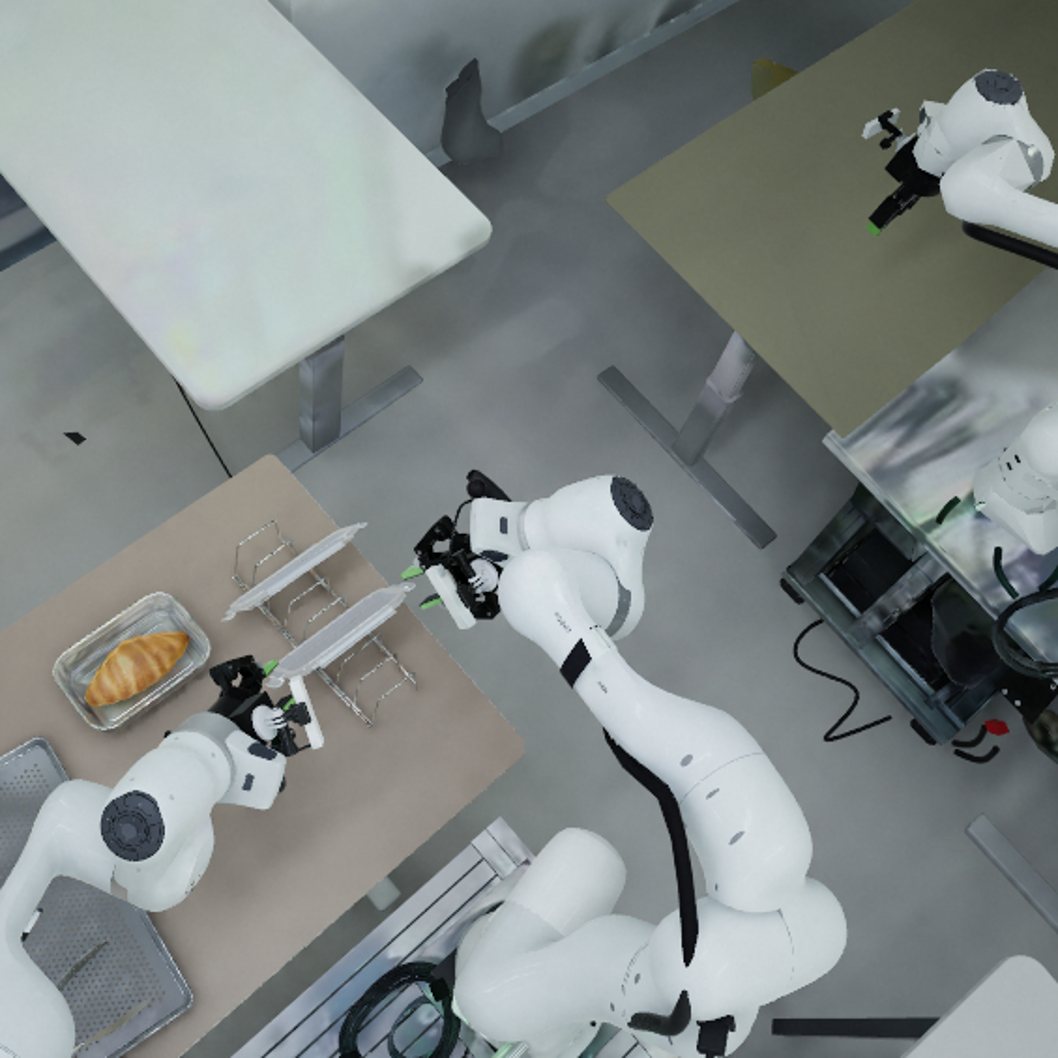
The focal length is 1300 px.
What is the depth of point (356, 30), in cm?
269.1
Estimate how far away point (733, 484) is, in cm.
303.7
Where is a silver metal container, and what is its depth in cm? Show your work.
Position in the image: (83, 661)
Opposite edges: (73, 705), (192, 618)
Size in the image = √((192 - 73)² + (705 - 618)²) = 147 px
True size ≈ 18.9 cm
Distance = focal length × true size / size in the image = 1300 × 18.9 / 147 = 167.1 cm
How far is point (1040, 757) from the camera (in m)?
2.84
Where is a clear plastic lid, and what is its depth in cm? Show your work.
Position in the image: (390, 598)
Opposite edges: (269, 687), (409, 583)
Size in the image = √((409 - 269)² + (687 - 583)²) = 174 px
True size ≈ 23.1 cm
Distance = focal length × true size / size in the image = 1300 × 23.1 / 174 = 172.6 cm
